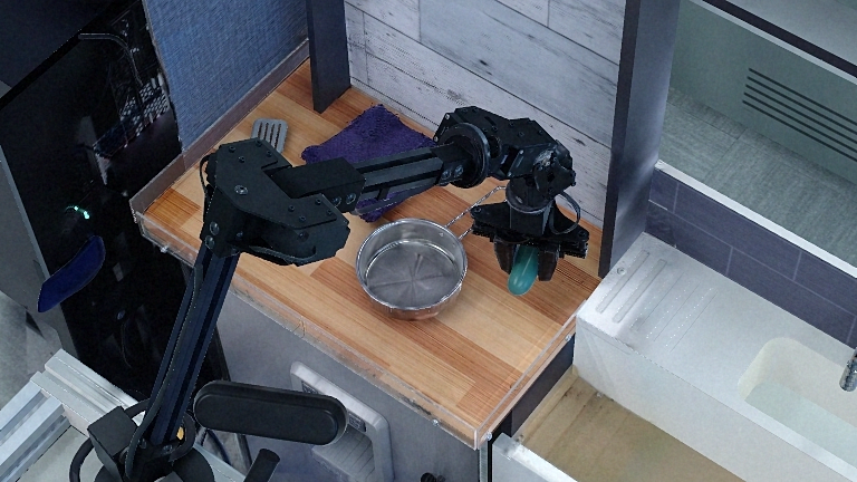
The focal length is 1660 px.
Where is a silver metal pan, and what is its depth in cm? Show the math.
Location: (394, 278)
Edge pixels: (427, 219), (454, 302)
Apparent size = sqrt((454 - 427)^2 + (302 - 219)^2) = 87 px
Actual size: about 8.1 cm
Distance = focal length * actual size / apparent size = 1660 * 8.1 / 87 = 154.6 cm
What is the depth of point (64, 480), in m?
1.442
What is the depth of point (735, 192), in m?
2.195
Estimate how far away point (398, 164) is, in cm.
121.2
